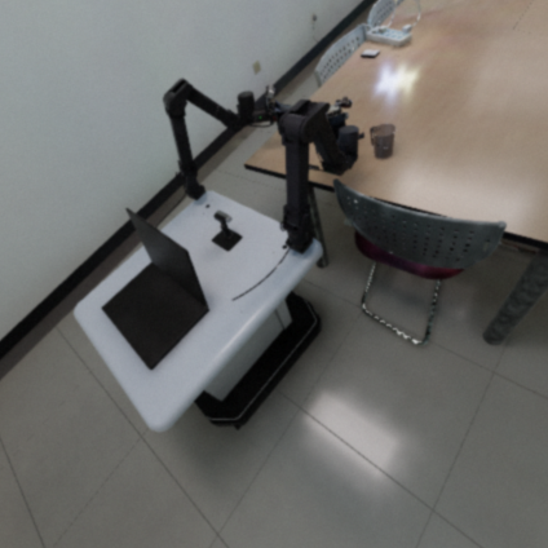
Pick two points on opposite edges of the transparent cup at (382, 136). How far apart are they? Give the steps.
True size ≈ 12.6 cm
Edge pixels: (382, 124), (382, 160)
Size in pixels = 160 - 124 = 36 px
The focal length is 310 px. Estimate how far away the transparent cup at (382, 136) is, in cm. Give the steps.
Distance = focal length · true size / size in pixels = 310 · 12.6 / 36 = 108.5 cm
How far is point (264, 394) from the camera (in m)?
1.480
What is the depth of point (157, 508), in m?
1.391
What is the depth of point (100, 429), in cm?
168.9
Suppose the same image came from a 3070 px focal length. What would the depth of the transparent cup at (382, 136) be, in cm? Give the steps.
Distance = focal length · true size / size in pixels = 3070 · 12.6 / 36 = 1074.5 cm
